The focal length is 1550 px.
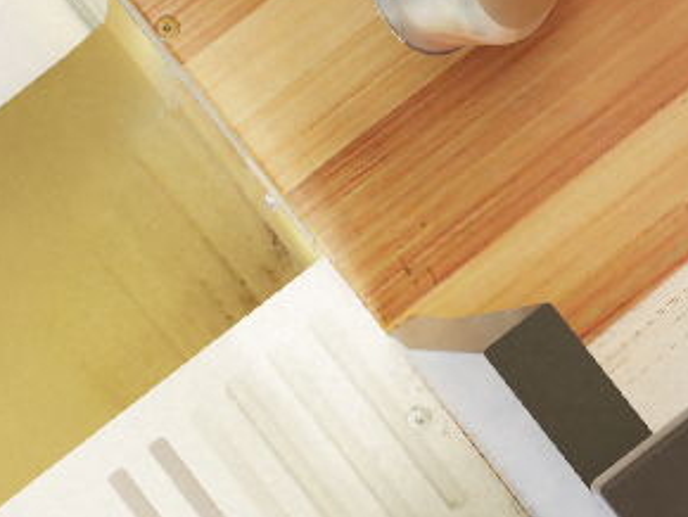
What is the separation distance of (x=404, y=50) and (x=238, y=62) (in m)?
0.06

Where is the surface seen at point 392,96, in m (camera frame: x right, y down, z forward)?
(0.017, -0.058, 0.553)

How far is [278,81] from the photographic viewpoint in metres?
0.55

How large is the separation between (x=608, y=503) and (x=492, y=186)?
36.8 centimetres

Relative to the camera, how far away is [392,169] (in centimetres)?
55.0

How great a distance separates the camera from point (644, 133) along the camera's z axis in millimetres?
549

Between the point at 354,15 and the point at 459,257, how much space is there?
0.09m

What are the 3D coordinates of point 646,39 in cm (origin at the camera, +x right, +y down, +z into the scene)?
(10.8, -7.8, 55.2)

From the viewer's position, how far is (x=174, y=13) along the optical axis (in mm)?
558

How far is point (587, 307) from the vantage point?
0.54 meters

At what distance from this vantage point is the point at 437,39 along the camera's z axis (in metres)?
0.49

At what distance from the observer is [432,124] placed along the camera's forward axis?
551 millimetres

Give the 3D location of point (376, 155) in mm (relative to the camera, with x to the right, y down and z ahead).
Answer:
(11, -37, 551)

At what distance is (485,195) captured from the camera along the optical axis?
0.55 meters

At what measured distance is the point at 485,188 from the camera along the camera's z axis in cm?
54.9
